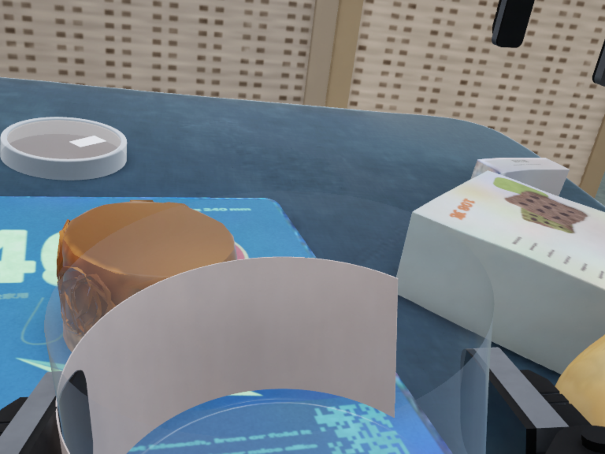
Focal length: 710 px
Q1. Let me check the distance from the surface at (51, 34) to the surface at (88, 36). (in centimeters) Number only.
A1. 4.6

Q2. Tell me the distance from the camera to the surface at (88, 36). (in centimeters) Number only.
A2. 91.2

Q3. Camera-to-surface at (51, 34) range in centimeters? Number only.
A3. 89.6

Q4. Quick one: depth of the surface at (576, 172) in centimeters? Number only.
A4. 118.5

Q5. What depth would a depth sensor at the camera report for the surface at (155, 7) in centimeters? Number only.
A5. 92.2

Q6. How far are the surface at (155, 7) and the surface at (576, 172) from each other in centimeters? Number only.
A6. 71.6

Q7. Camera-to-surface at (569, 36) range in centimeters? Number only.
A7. 107.7

